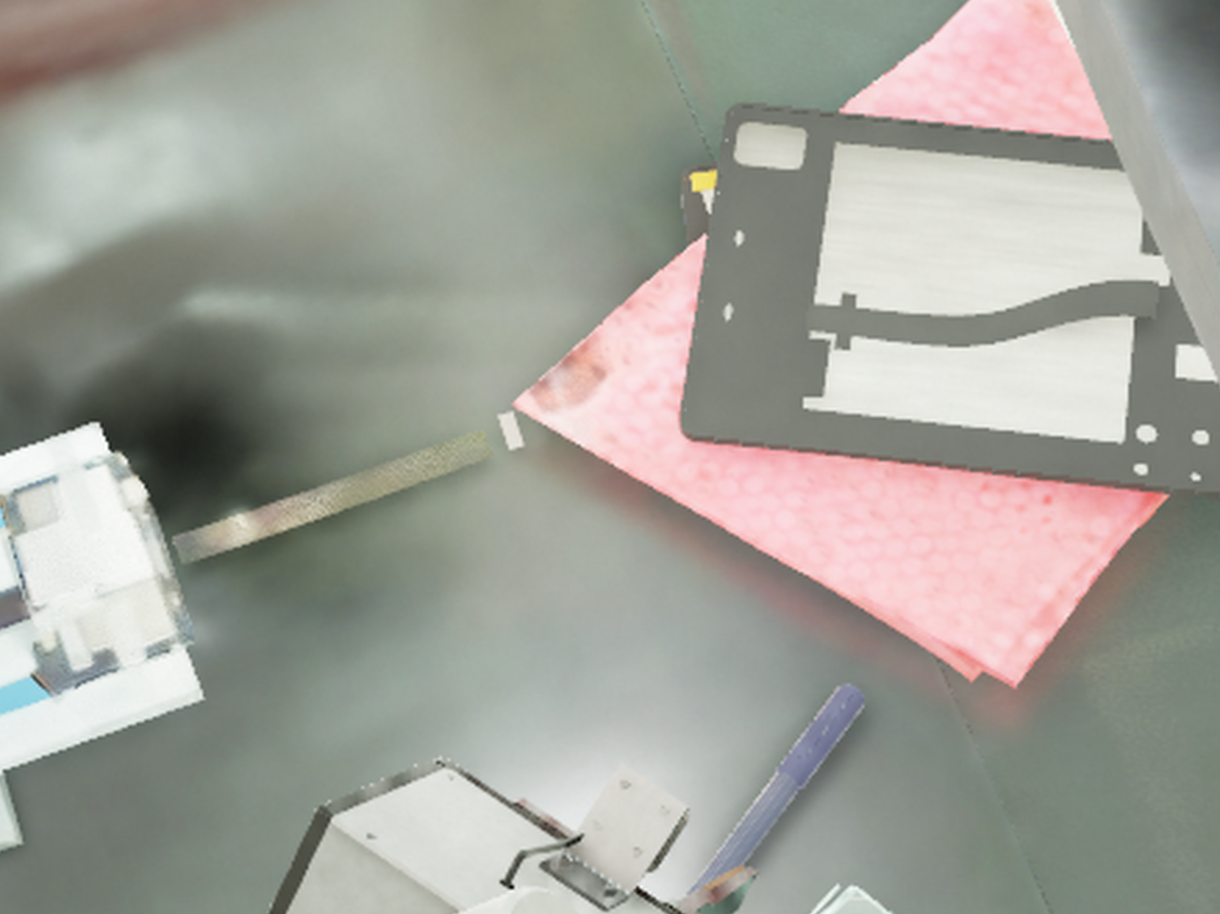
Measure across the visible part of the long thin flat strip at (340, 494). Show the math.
Real span ≈ 12.9 cm
Edge pixels: (178, 551), (488, 443)
Span in the image = √((488 − 178)² + (551 − 443)²) = 328 px
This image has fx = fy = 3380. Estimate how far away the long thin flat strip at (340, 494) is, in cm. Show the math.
Distance from the camera = focal length × real span ÷ span in the image = 3380 × 12.9 ÷ 328 = 132.9 cm
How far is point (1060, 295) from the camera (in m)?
1.34
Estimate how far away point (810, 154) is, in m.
1.37
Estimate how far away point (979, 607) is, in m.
1.28
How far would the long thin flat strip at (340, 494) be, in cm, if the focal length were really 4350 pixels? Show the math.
Distance from the camera = focal length × real span ÷ span in the image = 4350 × 12.9 ÷ 328 = 171.1 cm
